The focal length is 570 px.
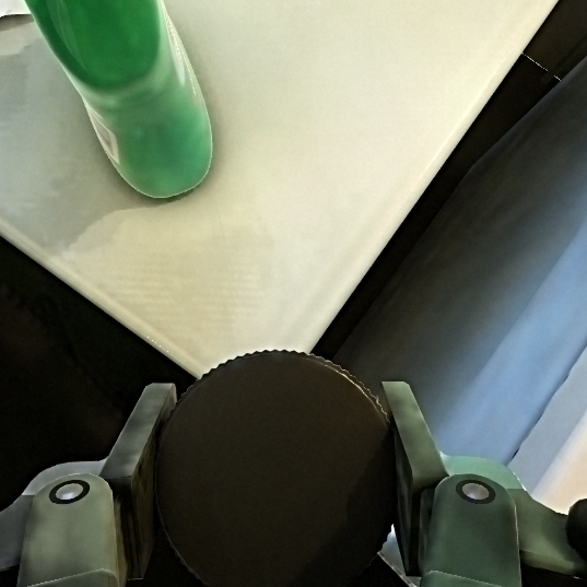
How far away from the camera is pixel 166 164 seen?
0.887ft

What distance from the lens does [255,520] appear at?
107 millimetres

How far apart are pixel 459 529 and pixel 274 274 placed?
22.6 centimetres

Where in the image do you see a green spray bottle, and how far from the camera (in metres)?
[159, 142], 0.255 metres

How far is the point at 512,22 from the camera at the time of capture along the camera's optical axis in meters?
0.322

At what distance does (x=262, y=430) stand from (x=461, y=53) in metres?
0.282

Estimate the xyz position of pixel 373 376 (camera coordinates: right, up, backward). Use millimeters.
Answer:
(92, -96, -655)

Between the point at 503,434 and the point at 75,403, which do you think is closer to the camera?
the point at 503,434

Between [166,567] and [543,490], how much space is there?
1.121 meters

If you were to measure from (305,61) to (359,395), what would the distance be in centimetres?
25.1

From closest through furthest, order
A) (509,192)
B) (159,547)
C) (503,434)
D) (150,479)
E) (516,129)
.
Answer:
(150,479) < (503,434) < (509,192) < (516,129) < (159,547)

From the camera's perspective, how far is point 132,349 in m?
1.203

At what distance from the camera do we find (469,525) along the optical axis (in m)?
0.078

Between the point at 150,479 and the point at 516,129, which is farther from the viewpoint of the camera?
the point at 516,129

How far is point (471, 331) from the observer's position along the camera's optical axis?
0.421 meters

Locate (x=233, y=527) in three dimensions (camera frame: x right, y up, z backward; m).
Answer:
(-0.011, -0.044, -0.107)

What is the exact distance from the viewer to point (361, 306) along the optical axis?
1.241 metres

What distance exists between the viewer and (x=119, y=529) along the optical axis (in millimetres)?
91
